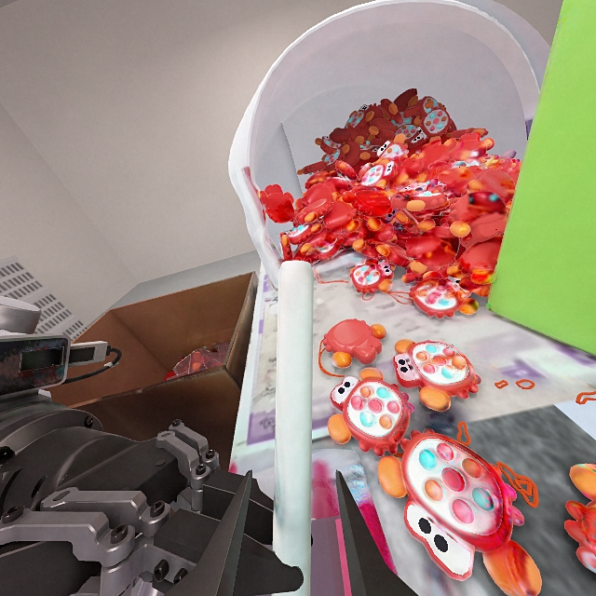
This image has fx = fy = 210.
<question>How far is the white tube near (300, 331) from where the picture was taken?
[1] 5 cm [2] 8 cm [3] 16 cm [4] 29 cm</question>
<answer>2</answer>
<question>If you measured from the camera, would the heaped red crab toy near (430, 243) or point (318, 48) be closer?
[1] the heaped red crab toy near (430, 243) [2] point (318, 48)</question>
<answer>1</answer>
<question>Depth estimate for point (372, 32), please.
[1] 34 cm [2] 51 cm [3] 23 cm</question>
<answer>2</answer>
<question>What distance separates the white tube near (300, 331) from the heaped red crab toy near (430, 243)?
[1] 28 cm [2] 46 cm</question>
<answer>2</answer>
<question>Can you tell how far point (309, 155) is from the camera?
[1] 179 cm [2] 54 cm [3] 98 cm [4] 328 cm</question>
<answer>3</answer>
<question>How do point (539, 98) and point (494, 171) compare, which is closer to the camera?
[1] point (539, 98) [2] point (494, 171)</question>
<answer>1</answer>
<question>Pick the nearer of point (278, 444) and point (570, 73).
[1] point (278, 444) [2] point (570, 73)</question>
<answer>1</answer>
